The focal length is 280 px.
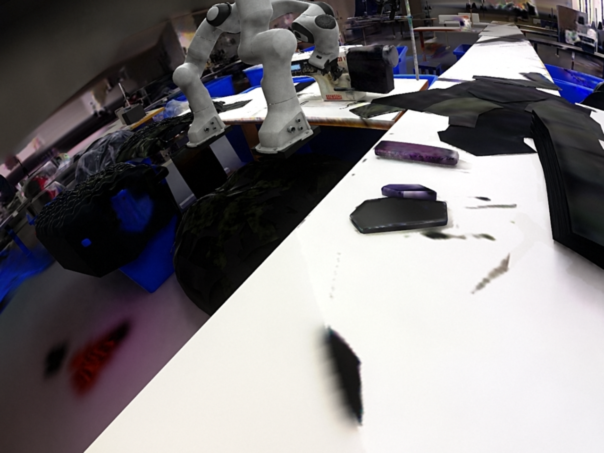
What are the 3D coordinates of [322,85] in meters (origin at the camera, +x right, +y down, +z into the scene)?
(0.096, -0.663, 1.184)

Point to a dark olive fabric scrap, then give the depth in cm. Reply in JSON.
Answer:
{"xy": [463, 113], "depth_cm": 83.0}

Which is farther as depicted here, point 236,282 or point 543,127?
point 236,282

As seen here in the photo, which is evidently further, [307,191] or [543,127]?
[307,191]

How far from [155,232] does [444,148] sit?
1.594m

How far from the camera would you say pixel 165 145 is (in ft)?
4.961

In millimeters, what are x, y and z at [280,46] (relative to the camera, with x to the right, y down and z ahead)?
(-64, -523, 690)

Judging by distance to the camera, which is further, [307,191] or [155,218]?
[155,218]

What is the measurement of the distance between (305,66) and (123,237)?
130.8 cm

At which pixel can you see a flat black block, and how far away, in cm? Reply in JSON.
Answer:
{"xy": [416, 217], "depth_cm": 51.7}

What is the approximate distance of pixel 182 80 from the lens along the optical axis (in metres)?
1.020

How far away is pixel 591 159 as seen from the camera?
37.6cm

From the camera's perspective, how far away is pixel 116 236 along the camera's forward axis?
1290 mm

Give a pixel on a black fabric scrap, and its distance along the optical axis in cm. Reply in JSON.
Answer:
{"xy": [518, 105], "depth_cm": 80.5}

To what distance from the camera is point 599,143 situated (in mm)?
403

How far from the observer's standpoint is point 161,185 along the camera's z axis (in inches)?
61.17

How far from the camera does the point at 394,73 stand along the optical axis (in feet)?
8.116

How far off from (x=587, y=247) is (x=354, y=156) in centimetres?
175.2

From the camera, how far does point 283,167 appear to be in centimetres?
151.8

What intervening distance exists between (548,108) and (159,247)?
6.987 ft
